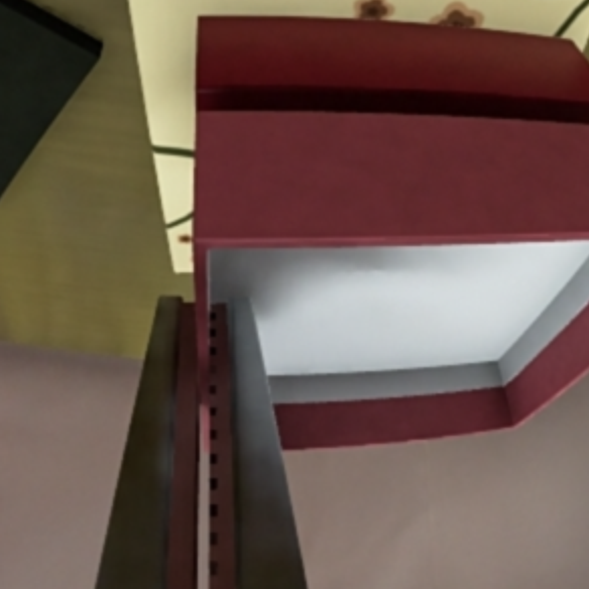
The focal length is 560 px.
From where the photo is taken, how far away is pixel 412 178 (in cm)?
6.5

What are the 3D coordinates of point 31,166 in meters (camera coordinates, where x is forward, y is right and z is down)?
(0.168, -0.088, -0.042)

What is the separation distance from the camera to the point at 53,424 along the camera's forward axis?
275 mm

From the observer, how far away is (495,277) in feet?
0.357

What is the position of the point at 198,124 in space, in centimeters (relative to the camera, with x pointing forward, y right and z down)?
(6.6, -1.2, -2.1)

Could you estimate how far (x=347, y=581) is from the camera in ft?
0.980

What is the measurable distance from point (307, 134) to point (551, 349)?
3.46 inches

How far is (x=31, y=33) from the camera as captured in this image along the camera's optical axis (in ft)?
0.382

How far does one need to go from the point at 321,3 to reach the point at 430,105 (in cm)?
3.0

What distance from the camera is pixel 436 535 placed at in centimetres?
32.8

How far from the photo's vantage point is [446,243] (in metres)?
0.061

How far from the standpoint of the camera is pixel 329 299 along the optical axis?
109 millimetres

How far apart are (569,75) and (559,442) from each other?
35.7 centimetres

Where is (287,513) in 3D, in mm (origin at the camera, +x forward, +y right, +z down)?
(67, 0, 28)

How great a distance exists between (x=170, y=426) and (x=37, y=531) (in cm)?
23.7

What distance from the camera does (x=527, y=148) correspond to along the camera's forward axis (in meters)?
0.071

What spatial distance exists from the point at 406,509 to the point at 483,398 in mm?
215
